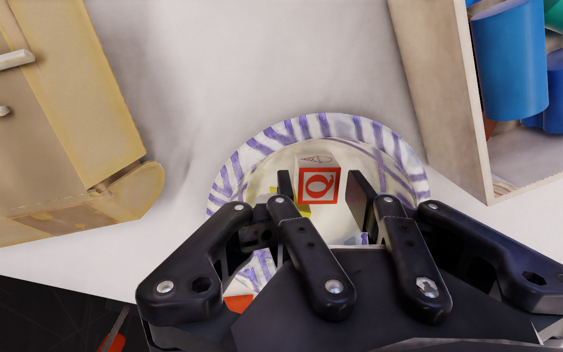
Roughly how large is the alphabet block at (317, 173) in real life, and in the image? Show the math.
Real size ≈ 3.8 cm
Edges: (317, 152), (317, 204)
Size in pixels = 204 − 152 = 52 px
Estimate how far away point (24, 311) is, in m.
1.259
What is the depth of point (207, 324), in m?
0.076
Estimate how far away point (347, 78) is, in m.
0.180
